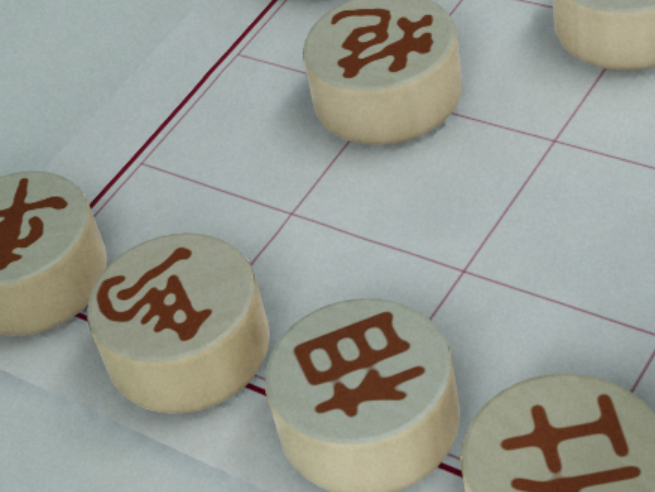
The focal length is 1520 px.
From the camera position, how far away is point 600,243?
22.7 cm

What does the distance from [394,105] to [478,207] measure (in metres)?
0.021

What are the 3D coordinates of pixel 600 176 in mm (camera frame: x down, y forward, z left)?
(-11, 237, -41)

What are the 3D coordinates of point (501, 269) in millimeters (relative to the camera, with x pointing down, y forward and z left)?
(3, 227, -25)

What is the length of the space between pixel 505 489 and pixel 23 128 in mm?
125

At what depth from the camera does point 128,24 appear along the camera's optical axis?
28.7 cm

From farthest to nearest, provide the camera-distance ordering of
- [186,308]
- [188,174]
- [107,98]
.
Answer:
[107,98]
[188,174]
[186,308]

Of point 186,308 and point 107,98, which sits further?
point 107,98

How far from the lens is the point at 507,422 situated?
0.192 m

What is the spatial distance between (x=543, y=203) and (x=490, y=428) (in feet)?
0.175

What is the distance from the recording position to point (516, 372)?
8.40 inches

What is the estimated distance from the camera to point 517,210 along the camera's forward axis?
0.234m

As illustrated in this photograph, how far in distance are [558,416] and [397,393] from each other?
2.0 cm

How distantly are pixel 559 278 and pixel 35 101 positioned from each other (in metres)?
0.106

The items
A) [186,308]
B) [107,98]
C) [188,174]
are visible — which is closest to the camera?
[186,308]

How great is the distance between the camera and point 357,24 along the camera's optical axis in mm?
250

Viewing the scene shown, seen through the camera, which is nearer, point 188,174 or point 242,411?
point 242,411

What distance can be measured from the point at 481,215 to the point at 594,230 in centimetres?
1.7

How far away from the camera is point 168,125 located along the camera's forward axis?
0.261 metres

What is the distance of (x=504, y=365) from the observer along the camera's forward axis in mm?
214

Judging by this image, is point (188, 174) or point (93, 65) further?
point (93, 65)

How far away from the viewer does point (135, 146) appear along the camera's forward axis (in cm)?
25.9

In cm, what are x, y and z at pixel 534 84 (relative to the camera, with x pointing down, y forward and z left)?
(-2.6, 25.3, -3.4)
